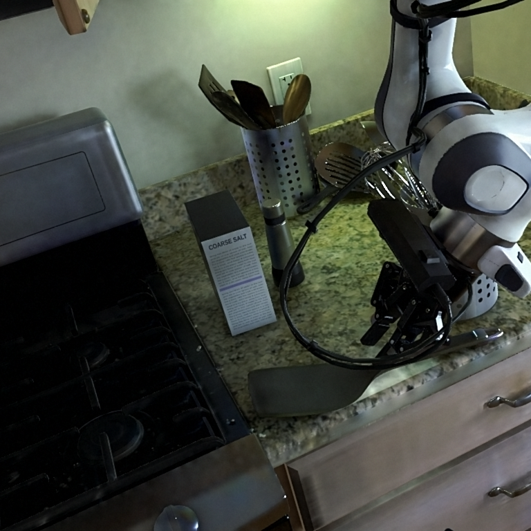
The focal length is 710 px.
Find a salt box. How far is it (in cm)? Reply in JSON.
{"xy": [227, 234], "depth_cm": 95.8}
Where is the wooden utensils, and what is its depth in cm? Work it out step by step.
Location: (259, 104)
Edge pixels: (230, 81), (273, 112)
Size in the image = sqrt((273 - 230)^2 + (112 - 81)^2) = 53 px
Actual size: about 8.5 cm
Distance from the camera = focal length * actual size / size in the image = 710 * 8.5 / 53 = 113.9 cm
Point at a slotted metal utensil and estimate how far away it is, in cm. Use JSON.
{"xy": [319, 162], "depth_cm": 91.0}
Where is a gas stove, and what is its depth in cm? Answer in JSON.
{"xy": [23, 453], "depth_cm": 86.6}
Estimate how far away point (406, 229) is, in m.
0.745
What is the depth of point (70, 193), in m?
1.096
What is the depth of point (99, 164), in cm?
110.0
